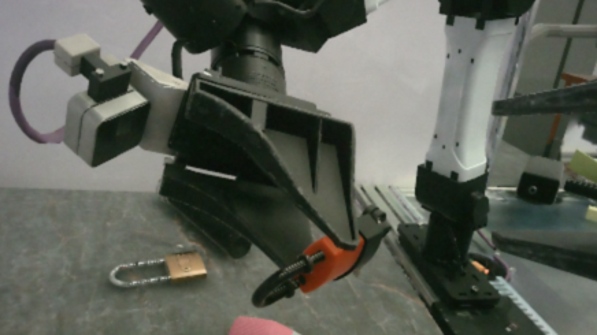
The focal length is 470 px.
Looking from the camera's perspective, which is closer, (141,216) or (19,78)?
(19,78)

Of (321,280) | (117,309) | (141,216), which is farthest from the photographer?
(141,216)

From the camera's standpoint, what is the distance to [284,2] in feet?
1.19

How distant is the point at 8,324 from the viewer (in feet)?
1.60

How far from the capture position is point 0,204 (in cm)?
72.9

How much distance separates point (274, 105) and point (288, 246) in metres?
0.09

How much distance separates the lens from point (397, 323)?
560 mm

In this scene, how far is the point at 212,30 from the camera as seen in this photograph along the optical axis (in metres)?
0.32

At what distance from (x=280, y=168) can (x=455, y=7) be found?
38.1 cm

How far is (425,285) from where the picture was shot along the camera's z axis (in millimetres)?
642

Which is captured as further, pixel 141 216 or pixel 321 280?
pixel 141 216

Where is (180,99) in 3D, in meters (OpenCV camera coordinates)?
(-0.073, -0.042, 0.287)

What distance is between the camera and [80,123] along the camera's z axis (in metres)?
0.26

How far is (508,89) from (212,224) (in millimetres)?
664

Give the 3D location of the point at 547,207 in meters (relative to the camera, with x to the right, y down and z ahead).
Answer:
(0.503, 0.080, 0.947)

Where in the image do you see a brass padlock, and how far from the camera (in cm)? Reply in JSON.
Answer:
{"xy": [188, 267], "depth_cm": 59.4}

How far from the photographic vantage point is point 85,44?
0.878ft

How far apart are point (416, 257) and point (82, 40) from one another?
0.55m
